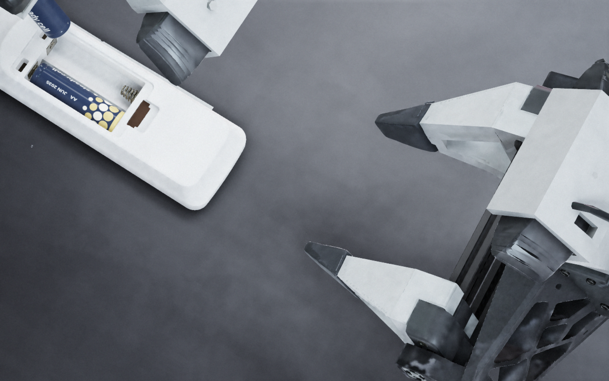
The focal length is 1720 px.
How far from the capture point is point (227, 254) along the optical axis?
86.3 centimetres

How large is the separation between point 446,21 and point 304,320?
17.9cm

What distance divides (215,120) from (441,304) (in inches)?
7.63

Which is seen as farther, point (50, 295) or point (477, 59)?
point (477, 59)

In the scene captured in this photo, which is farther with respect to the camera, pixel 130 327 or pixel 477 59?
pixel 477 59

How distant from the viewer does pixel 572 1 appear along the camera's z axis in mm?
920

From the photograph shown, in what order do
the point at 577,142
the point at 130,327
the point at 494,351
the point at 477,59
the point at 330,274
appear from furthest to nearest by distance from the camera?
the point at 477,59, the point at 130,327, the point at 330,274, the point at 494,351, the point at 577,142

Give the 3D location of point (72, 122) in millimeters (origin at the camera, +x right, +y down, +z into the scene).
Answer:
(-115, -34, 858)

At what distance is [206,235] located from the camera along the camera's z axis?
0.86m

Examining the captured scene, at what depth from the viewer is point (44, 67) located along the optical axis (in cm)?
86.2

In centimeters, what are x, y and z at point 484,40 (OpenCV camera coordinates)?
(9.5, -7.9, 90.8)

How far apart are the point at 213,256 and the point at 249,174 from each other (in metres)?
0.05

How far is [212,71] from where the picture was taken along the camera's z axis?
88.9 centimetres

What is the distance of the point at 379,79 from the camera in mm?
897

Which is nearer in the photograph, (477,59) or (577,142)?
(577,142)

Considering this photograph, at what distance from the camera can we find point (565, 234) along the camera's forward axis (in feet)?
2.07

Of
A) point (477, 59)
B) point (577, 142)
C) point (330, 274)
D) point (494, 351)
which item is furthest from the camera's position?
point (477, 59)

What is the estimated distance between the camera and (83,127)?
2.812ft

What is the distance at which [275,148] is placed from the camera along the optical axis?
34.68 inches

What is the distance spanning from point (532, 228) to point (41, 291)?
12.15 inches

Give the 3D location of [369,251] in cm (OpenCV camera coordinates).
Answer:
(3.3, 3.1, 87.0)

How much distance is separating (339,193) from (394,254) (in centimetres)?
4.2

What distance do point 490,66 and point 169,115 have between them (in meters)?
0.17
